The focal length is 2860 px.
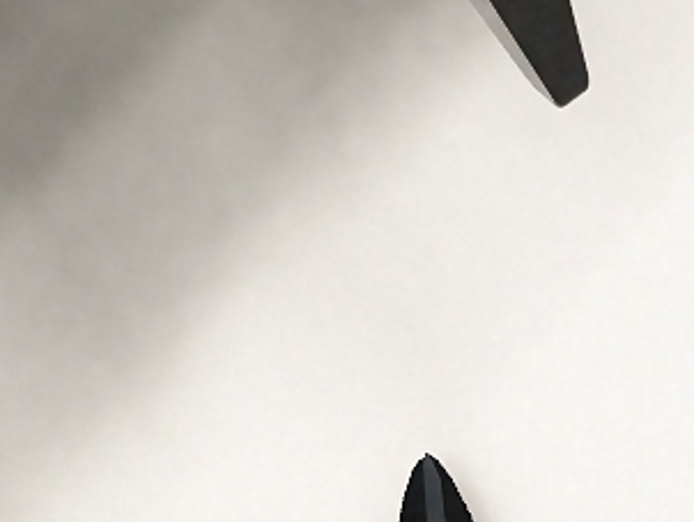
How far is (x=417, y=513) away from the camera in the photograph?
319 mm

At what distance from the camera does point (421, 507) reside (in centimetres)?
32.0

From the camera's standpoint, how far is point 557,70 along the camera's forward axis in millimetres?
278

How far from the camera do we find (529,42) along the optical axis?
276 millimetres

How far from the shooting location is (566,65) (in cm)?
27.8

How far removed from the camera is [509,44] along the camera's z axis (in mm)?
283
